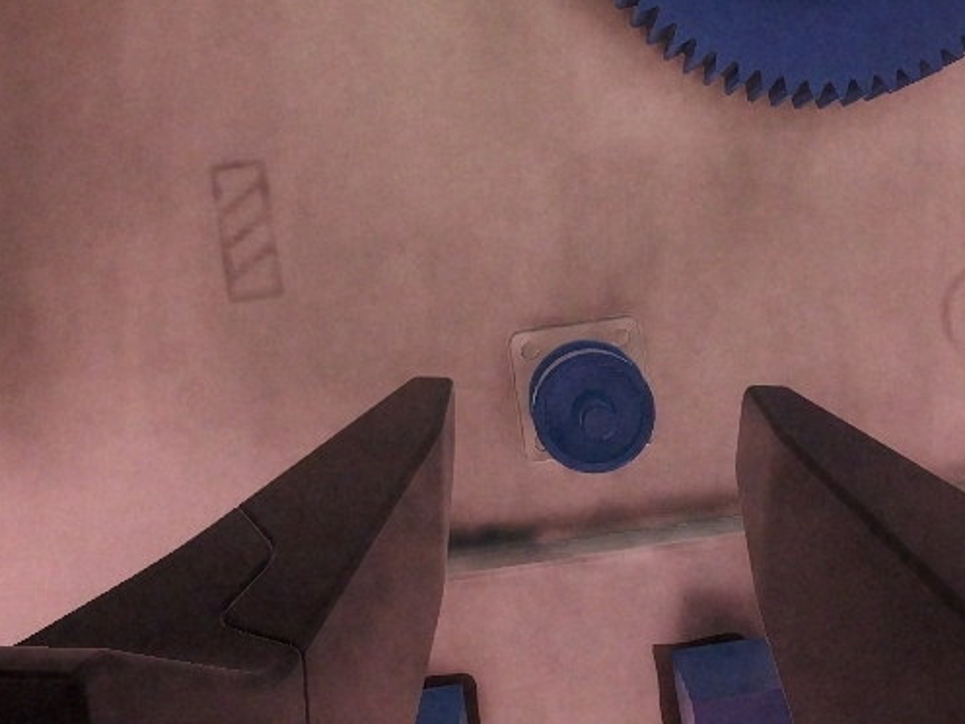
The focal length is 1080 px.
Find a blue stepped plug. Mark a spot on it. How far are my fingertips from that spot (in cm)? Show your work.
Where the fingertips would meet: at (595, 430), depth ≈ 11.1 cm
Blue stepped plug: at (600, 433), depth ≈ 11.4 cm
Ahead = object depth − fingertip depth = 11.4 − 11.1 = 0.3 cm
Right of the fingertips ≈ 0.1 cm
Down from the fingertips ≈ 0.1 cm
Total distance = √(ahead² + right² + down²) = √(0.3² + 0.1² + 0.1²) = 0.3 cm
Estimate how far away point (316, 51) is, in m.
0.15
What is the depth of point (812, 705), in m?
0.09
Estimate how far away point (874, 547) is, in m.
0.07
